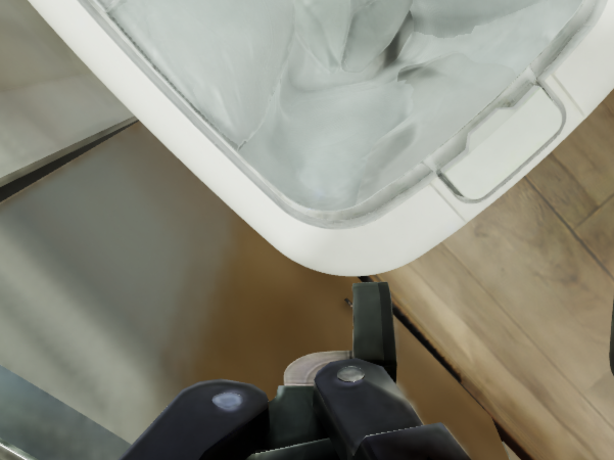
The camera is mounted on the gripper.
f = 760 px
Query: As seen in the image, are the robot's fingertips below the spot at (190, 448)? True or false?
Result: False
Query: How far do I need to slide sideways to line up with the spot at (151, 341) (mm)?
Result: Left by 149 millimetres
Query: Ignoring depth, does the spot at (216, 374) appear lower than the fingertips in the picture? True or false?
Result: True
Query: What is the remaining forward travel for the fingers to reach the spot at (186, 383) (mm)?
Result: 231 millimetres
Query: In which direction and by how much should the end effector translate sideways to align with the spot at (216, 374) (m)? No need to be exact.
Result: Left by 0.12 metres
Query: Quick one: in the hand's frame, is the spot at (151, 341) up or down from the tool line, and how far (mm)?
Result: Down by 130 millimetres
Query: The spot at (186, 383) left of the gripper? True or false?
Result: True
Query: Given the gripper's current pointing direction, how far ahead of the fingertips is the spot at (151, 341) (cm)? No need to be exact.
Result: 24 centimetres
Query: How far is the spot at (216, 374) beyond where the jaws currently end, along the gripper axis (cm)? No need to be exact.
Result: 27 centimetres
